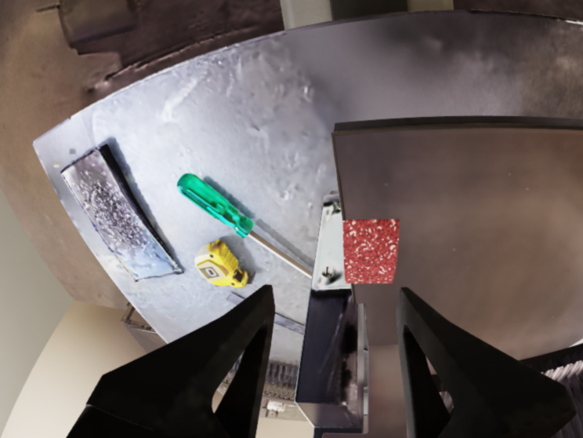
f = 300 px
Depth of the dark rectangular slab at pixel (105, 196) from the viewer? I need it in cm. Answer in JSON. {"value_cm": 34.2}
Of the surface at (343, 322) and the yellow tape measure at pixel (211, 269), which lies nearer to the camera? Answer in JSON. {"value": "surface at (343, 322)"}
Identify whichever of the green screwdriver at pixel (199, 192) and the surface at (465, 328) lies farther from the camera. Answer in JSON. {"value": "green screwdriver at pixel (199, 192)"}
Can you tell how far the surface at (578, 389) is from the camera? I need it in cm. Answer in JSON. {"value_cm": 15.5}
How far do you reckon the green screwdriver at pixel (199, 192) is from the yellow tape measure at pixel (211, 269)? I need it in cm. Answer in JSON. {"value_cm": 10.3}
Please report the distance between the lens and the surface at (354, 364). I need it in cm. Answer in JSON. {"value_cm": 14.3}
